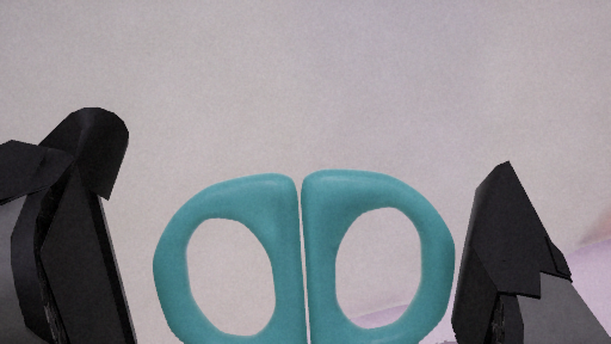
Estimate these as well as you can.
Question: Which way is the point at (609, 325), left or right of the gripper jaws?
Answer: right

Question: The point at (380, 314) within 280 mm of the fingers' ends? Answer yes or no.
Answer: yes

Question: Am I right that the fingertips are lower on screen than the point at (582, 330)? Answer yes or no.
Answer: no

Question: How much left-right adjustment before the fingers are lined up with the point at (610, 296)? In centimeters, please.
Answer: right by 10.7 cm

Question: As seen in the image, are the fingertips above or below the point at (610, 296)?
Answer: above

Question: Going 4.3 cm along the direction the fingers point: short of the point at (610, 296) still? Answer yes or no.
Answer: yes

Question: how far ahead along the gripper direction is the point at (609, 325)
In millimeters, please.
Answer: about 48 mm

